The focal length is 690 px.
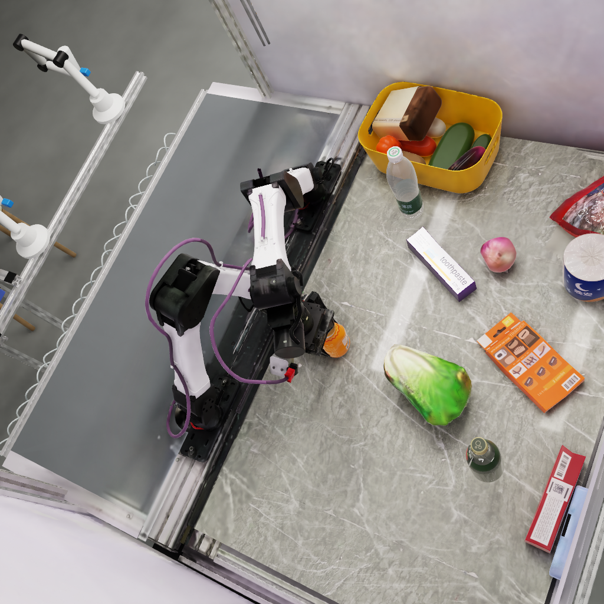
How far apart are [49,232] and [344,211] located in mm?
930

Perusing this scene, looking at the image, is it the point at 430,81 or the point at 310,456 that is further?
the point at 430,81

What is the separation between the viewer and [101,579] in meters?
1.045

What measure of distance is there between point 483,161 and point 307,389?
0.645m

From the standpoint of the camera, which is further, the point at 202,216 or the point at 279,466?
the point at 202,216

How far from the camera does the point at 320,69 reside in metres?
1.784

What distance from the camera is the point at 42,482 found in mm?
1566

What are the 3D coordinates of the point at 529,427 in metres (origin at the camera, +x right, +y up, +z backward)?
(0.451, -0.250, -1.376)

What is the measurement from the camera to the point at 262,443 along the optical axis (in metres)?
1.541

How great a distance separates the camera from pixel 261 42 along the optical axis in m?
1.783

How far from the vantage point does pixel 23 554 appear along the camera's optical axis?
3.208 feet

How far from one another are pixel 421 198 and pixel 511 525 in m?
0.740

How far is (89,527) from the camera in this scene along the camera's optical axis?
58.39 inches

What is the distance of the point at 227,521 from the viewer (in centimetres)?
149.3

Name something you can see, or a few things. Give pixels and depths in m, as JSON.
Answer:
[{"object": "glass bottle", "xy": [489, 471], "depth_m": 1.267}, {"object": "long red box", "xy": [551, 495], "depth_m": 1.273}, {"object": "green leafy vegetable", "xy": [419, 383], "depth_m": 1.381}, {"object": "clear bottle", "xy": [410, 201], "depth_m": 1.576}, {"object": "orange box", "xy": [553, 373], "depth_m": 1.380}]

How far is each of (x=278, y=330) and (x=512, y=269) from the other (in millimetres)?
581

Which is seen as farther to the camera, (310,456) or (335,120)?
(335,120)

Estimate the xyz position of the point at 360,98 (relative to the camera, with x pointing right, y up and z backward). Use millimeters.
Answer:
(153, 535, -1828)
